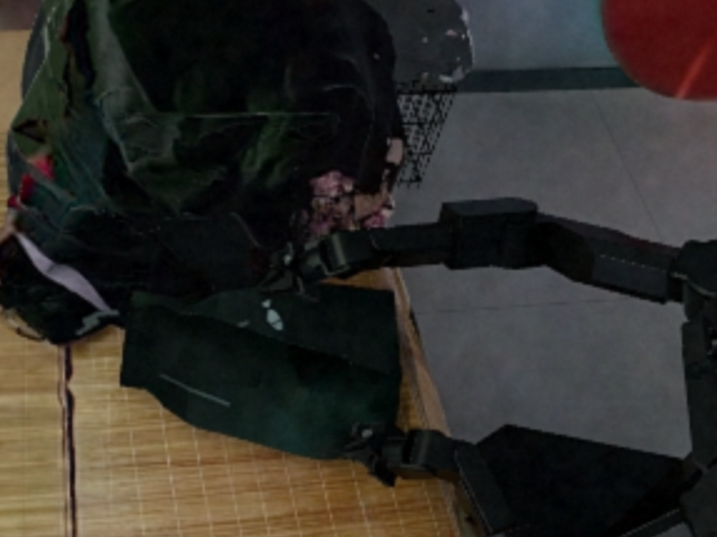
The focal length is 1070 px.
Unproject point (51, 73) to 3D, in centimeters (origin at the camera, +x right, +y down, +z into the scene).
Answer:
(-57.3, -36.6, 197.2)

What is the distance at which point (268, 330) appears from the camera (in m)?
1.911

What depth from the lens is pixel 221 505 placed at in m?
1.836

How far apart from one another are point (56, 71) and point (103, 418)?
65.1cm

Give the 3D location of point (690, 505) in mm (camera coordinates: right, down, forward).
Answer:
(463, 335, 1558)

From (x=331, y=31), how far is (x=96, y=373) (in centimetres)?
81.4

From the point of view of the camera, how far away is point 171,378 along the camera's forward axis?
1948 mm

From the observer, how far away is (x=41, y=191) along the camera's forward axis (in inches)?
77.12

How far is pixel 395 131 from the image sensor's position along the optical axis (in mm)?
2138

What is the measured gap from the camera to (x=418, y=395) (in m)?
2.063

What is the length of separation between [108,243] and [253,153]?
1.004 feet

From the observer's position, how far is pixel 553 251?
1952 millimetres

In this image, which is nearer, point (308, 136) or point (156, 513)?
point (156, 513)

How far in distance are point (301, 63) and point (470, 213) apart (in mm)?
459

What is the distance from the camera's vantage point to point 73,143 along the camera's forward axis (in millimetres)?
1914

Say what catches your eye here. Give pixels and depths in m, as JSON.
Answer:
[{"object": "dark green folded shorts", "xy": [308, 375], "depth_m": 2.012}]

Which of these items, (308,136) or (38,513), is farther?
(308,136)

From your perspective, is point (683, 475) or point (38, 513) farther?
point (683, 475)
